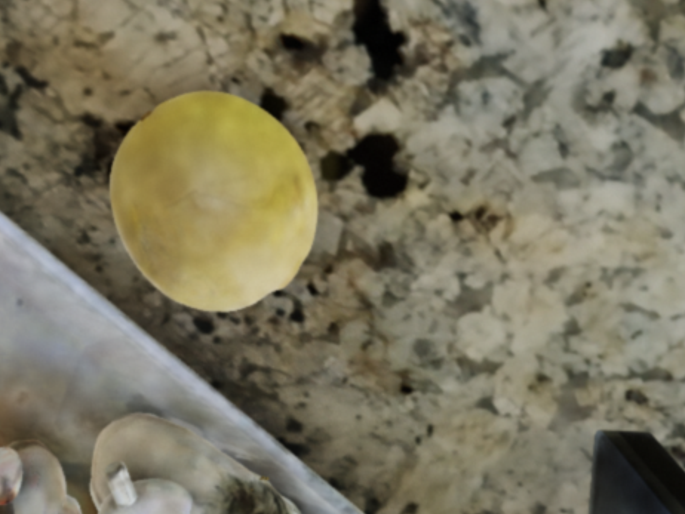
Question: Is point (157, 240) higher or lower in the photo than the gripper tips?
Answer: higher

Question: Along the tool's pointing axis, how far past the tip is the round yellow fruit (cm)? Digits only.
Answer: 6.5

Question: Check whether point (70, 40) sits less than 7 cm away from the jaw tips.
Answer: no

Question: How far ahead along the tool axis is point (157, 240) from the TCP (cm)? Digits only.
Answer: 6.6

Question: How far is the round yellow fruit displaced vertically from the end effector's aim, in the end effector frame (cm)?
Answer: up 3.1

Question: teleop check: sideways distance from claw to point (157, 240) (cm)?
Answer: left 3.4

